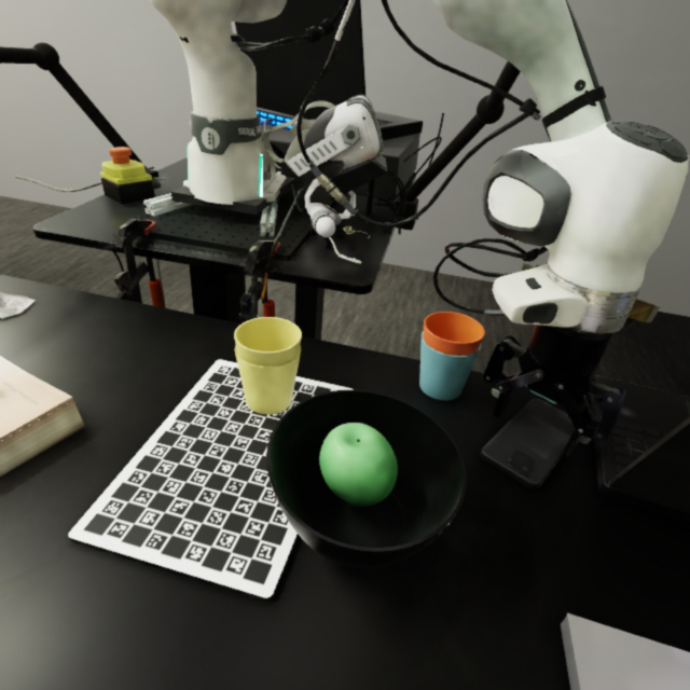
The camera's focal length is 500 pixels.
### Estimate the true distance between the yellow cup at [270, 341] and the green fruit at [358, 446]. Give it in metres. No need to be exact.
about 0.22 meters

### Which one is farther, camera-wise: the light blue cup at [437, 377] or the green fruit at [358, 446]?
the light blue cup

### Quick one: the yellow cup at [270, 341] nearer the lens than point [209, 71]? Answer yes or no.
yes

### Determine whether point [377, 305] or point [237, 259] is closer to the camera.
point [237, 259]

